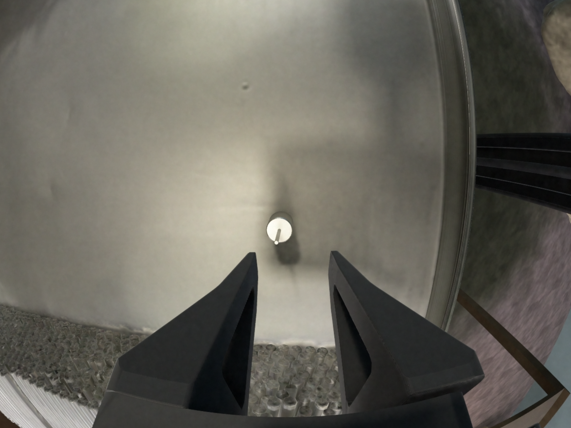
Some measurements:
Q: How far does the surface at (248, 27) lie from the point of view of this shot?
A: 6.1 in from the camera.
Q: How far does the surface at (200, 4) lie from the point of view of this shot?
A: 6.0 in from the camera.
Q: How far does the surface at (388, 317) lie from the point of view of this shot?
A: 2.3 in from the camera.
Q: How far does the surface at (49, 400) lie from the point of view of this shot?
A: 4.8 in from the camera.
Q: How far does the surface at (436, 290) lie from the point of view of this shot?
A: 7.1 in from the camera.
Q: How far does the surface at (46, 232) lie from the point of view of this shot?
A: 7.5 in from the camera.
